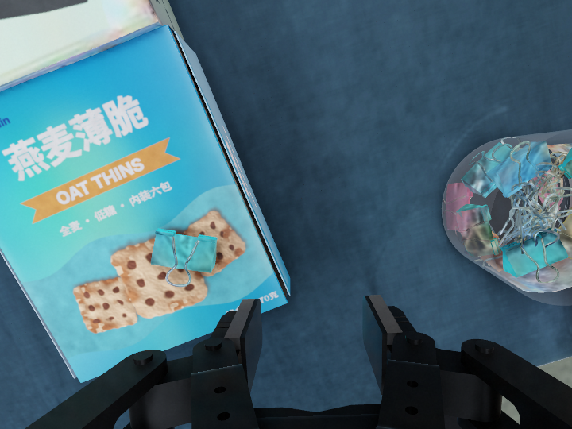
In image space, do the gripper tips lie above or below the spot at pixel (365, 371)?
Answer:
above
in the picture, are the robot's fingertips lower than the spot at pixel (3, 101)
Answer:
yes
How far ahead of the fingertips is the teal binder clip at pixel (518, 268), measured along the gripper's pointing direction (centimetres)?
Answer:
approximately 6.8 cm
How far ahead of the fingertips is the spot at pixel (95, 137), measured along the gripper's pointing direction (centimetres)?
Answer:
approximately 6.0 cm
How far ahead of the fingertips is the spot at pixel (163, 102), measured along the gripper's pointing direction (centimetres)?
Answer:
approximately 6.3 cm
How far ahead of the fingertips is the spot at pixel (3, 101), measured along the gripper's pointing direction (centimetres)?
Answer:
approximately 5.9 cm
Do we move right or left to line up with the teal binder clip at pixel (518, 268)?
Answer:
right
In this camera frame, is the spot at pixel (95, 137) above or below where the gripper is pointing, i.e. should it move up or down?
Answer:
up
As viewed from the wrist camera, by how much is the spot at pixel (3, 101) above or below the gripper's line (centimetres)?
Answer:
up: 9.4 cm
